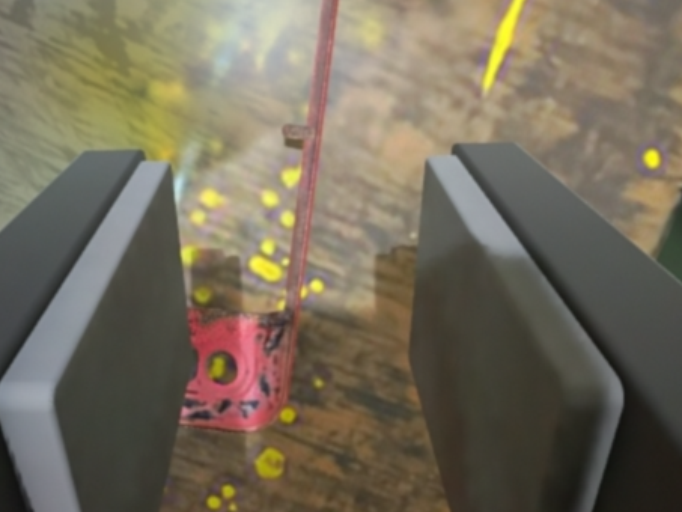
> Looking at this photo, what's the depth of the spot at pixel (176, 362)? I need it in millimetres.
64 millimetres
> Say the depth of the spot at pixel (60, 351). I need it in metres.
0.03 metres
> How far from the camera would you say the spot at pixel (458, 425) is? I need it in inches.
2 inches
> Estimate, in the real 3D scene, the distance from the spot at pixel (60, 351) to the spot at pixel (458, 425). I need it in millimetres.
34 millimetres
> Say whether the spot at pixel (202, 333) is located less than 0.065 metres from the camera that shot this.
no
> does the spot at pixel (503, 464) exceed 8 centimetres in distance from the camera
no
